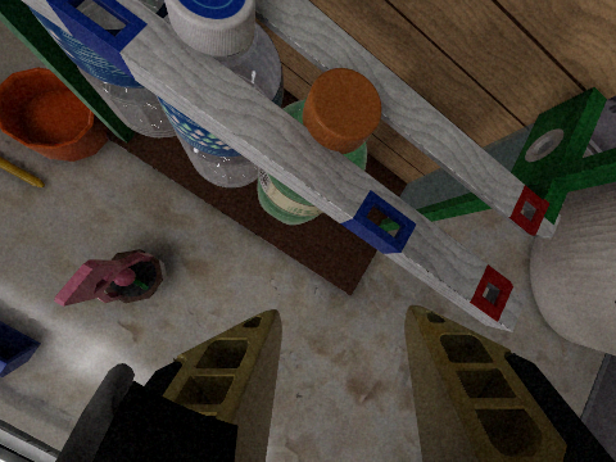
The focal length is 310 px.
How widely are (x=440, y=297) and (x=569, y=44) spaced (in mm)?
299

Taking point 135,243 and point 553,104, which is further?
point 135,243

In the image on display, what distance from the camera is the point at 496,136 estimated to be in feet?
0.779

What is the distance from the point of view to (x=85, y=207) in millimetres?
323

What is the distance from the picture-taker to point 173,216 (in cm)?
33.7

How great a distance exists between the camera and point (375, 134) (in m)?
0.334

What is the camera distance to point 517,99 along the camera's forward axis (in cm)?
20.0

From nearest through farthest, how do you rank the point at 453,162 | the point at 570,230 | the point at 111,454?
the point at 111,454 < the point at 453,162 < the point at 570,230

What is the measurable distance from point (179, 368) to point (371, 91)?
11.4cm

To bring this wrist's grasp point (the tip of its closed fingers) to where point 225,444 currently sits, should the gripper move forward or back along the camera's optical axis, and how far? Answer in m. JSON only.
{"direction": "back", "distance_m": 0.099}

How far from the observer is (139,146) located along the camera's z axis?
12.96 inches

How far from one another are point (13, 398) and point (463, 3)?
456 millimetres

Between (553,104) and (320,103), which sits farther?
(553,104)

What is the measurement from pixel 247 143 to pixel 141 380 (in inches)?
11.58

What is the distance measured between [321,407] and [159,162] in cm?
31.0

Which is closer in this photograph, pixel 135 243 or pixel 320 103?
pixel 320 103

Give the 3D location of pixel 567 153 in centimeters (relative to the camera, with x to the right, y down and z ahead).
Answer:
(14.2, -4.2, 15.5)

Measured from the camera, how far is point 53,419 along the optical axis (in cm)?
30.2

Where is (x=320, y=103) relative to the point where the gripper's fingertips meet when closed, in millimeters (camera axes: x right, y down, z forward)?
(-8, -78, 2)

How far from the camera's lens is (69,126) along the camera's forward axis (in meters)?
0.320

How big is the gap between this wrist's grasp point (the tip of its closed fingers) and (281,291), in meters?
0.241

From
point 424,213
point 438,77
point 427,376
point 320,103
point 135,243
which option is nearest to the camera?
point 427,376

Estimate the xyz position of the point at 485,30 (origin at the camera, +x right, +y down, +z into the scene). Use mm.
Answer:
(107, -120, 176)

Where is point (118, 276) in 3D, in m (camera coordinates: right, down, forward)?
(-0.146, 0.036, 0.263)

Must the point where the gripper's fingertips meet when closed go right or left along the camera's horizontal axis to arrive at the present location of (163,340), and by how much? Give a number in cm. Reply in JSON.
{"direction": "left", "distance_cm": 15.2}

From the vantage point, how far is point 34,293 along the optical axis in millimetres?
309

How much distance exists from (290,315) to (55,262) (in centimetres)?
22.3
